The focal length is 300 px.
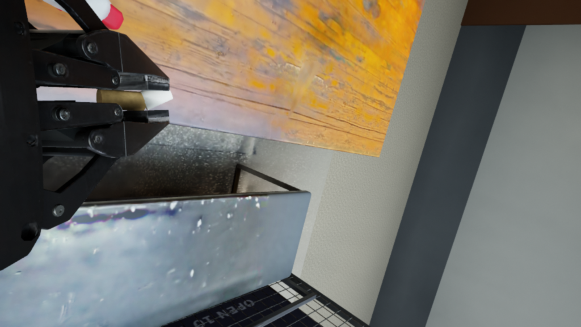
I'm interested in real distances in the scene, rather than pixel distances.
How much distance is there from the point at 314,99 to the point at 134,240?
0.580m

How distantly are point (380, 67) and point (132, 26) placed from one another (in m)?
0.753

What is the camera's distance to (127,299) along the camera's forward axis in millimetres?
797

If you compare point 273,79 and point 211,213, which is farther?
point 211,213

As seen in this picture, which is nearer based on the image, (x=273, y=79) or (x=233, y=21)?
(x=233, y=21)

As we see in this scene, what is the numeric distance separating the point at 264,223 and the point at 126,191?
57.3 centimetres

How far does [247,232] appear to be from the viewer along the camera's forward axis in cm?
106.9

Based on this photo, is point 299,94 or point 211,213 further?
point 211,213

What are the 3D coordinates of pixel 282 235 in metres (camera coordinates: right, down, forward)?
(-0.031, 0.293, 1.230)

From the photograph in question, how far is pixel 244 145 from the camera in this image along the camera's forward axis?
1589mm

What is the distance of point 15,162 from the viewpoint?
0.060 metres

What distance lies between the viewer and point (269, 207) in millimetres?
1121

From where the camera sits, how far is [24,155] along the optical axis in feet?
0.203

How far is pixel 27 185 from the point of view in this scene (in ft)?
0.206

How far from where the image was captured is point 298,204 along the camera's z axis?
1.252 m

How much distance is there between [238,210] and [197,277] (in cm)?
24.1

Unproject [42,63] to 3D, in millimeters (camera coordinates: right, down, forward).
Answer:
(-67, -27, 82)

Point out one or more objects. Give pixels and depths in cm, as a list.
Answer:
- black wire mesh fence [332, 305]: 134.5 cm
